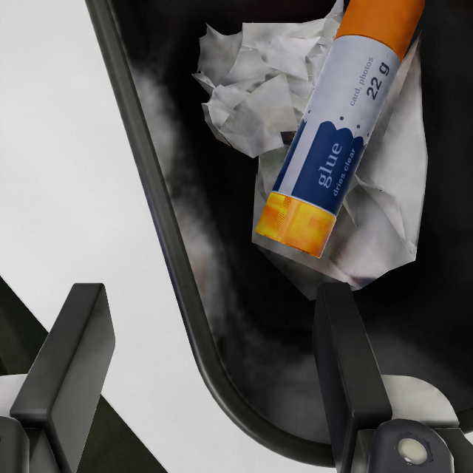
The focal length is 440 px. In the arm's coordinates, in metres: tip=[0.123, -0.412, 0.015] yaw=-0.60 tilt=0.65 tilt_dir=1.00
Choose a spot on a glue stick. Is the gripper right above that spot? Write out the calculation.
Glue stick: at (349, 76)
Going straight down, the gripper lands at: (220, 300)
Offset right in the picture ≈ 0.044 m
Offset up in the picture ≈ 0.077 m
Picture right, in the arm's axes = (cos(yaw), sin(yaw)) = (cos(-0.60), sin(-0.60)) = (0.825, -0.565)
Picture up, in the arm's axes = (-sin(yaw), cos(yaw)) = (0.565, 0.825)
Move = offset right × picture right + offset up × picture up = 0.044 × (0.825, -0.565) + 0.077 × (0.565, 0.825) = (0.080, 0.039) m
New position = tip + move = (0.123, -0.412) + (0.080, 0.039) = (0.203, -0.373) m
Distance to move = √(0.080² + 0.039²) = 0.089 m
Lined up (within 0.02 m)? 0.089 ≥ 0.02, so no
